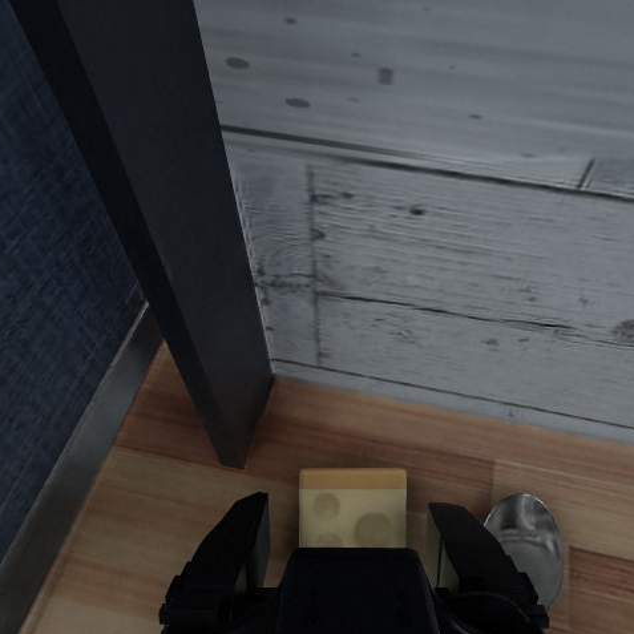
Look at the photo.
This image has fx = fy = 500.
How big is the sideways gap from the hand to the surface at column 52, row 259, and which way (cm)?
11.7 cm left to line up with the surface at column 52, row 259.
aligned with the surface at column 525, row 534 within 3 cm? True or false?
False
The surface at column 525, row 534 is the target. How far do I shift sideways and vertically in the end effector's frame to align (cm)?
Aligning the claw with the surface at column 525, row 534 in the tool frame takes 6.7 cm right and 1.3 cm down.
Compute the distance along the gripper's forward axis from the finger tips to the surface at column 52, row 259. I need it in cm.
5.4 cm ahead.
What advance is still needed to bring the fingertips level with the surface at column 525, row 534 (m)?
Still 0.014 m.
